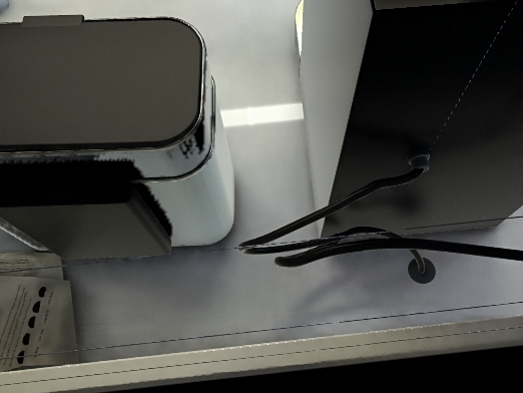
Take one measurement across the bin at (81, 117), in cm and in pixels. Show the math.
Actual size ≈ 22.6 cm
Edge pixels: (62, 15), (62, 258)
Size in pixels = 258 - 15 = 243 px
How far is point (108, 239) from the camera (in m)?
0.43
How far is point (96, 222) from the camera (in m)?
0.39
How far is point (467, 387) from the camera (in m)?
1.26
